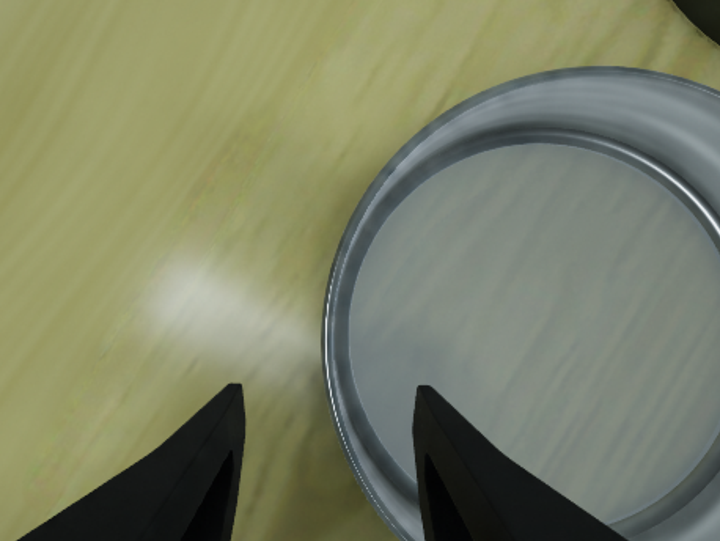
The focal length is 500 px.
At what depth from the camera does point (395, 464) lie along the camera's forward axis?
166mm

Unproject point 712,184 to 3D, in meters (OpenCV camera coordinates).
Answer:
(0.112, -0.027, 0.172)

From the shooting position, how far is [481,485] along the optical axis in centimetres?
7.0

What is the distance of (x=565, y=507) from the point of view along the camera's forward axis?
0.066m

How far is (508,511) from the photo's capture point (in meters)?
0.064

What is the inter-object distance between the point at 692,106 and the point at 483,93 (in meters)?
0.060

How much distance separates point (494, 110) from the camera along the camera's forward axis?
0.503ft

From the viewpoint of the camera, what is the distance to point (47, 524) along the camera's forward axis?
0.056 metres

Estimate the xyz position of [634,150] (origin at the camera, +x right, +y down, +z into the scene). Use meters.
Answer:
(0.091, -0.040, 0.178)

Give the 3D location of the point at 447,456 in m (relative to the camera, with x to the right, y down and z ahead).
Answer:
(0.014, 0.032, 0.086)

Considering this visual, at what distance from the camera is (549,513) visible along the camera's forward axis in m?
0.064

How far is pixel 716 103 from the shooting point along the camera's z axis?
143 millimetres

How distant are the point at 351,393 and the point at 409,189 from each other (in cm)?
7.2

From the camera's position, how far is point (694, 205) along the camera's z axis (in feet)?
0.585
